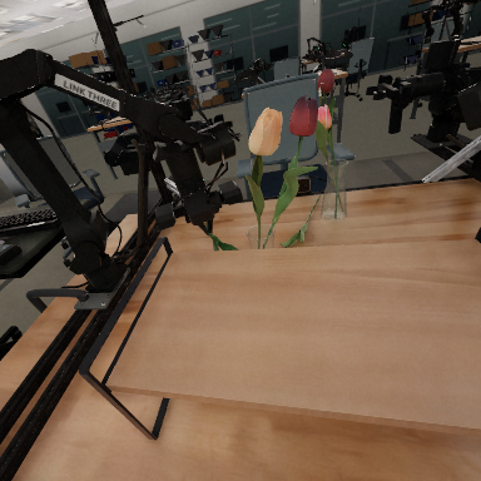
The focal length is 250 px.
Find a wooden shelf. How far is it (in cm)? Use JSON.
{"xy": [462, 357], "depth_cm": 19.0}
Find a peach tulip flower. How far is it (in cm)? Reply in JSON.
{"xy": [259, 135], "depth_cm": 24.0}
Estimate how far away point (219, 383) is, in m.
0.210
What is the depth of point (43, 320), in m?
0.532
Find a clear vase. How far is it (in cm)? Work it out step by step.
Position in the image: (331, 199)
Opposite edges: (333, 222), (334, 166)
Size in the image = √((334 - 333)² + (222 - 166)²) = 56 px
Actual size ≈ 13.4 cm
Depth = focal length × actual size / size in the image = 250 × 13.4 / 56 = 59.8 cm
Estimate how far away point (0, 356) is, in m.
0.705
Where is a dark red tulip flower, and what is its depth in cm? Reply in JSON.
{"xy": [325, 88], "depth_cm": 51.4}
